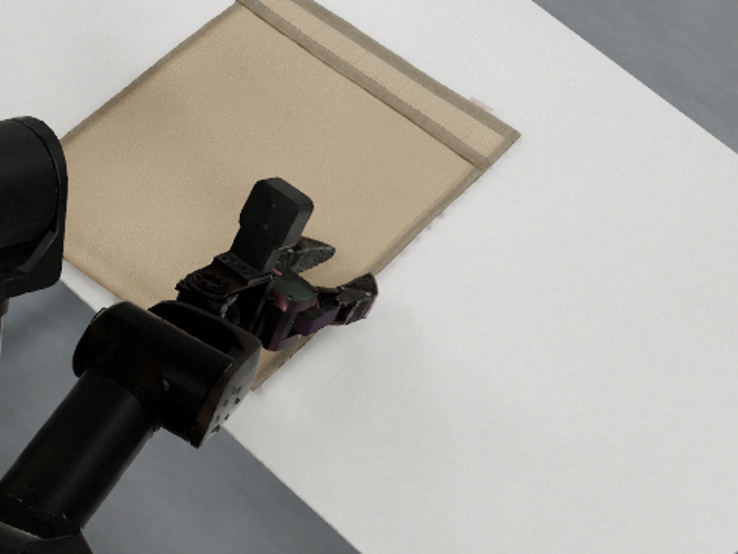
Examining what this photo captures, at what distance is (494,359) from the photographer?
2238mm

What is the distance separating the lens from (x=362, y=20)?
2490 mm

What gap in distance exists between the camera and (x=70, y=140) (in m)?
2.362

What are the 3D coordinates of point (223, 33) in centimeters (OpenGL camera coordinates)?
(-14.8, 24.8, -246.1)

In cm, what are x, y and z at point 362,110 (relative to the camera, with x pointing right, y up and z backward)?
(-0.6, 16.5, -240.9)

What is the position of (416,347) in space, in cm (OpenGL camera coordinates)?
(4.4, -6.5, -224.1)

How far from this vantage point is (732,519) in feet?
7.048

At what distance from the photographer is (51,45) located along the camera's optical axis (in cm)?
244.3

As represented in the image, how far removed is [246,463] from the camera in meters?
3.097

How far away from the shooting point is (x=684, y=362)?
7.381 ft

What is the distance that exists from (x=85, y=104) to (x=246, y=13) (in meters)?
0.202

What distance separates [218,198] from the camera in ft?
7.641

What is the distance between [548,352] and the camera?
224.8 cm
